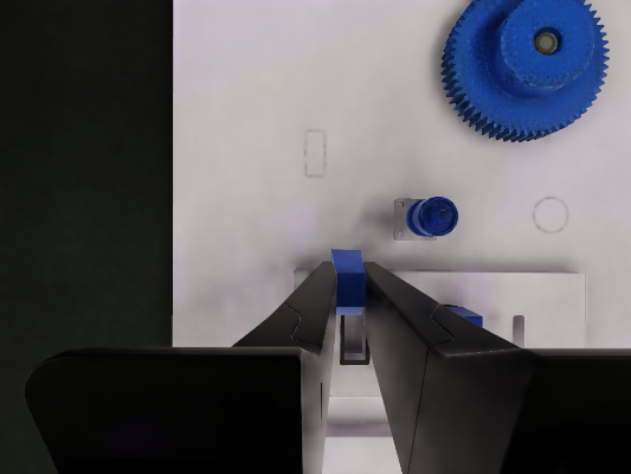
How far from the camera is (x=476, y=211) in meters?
0.141

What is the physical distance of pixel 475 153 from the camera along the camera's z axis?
0.464 ft

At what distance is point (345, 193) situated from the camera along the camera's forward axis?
141 mm

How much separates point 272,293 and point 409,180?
0.243ft

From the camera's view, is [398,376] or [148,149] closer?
[398,376]

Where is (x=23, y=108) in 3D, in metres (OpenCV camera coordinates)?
(-0.128, -0.056, 0.148)

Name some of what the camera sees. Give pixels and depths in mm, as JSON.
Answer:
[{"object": "blue grooved cylinder", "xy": [423, 217], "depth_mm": 116}]

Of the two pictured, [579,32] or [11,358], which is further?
[11,358]

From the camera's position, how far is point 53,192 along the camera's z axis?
0.485 feet

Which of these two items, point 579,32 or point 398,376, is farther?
point 579,32

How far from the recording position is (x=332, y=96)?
14.1cm

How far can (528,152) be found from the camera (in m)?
0.141

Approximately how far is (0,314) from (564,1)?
0.845 ft

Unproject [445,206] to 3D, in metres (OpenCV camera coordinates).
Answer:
(0.045, -0.010, 0.116)

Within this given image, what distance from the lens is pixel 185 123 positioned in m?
0.141

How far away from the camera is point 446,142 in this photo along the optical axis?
0.464 feet

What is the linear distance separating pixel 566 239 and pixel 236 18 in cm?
16.7

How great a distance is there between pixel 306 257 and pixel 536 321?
3.75 inches
